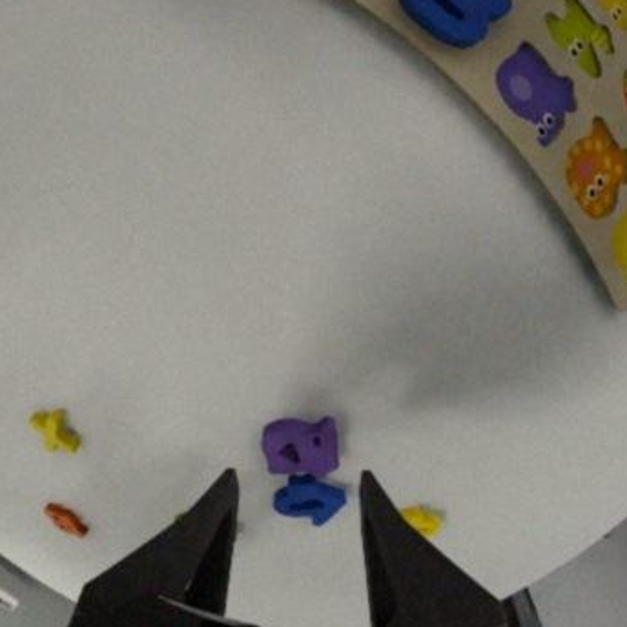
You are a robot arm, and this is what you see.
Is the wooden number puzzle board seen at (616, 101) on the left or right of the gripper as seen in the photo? right
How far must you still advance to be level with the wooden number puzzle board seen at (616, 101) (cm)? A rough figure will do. 3 centimeters
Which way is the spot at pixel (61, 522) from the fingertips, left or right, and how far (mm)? left by 198 millimeters
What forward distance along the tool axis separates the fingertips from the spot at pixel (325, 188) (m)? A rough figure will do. 0.03 meters
